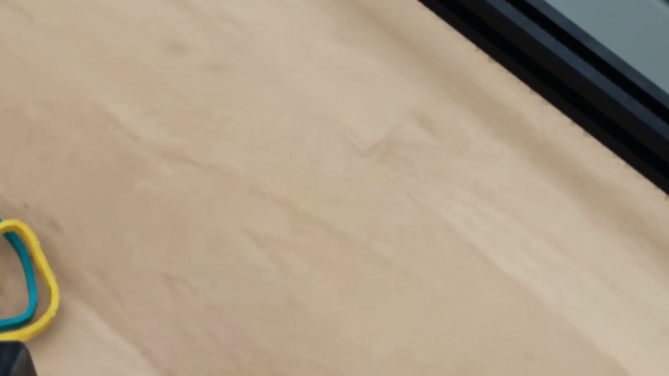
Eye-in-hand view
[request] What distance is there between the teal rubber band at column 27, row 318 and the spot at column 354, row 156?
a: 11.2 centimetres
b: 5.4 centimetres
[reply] a
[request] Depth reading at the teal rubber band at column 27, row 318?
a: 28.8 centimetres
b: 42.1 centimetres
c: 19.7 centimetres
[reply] a
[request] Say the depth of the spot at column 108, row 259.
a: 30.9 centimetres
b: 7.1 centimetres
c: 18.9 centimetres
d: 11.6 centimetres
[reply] a
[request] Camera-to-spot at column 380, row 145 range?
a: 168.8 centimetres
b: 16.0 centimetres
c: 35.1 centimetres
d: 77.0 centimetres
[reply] c
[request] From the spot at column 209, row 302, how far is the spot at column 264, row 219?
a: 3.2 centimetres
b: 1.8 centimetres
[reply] a
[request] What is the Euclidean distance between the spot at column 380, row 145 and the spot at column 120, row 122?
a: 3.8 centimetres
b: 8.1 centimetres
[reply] b
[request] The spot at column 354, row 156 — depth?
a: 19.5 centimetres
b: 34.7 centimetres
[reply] b
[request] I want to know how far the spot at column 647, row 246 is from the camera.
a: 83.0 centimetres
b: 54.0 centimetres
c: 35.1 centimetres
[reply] c
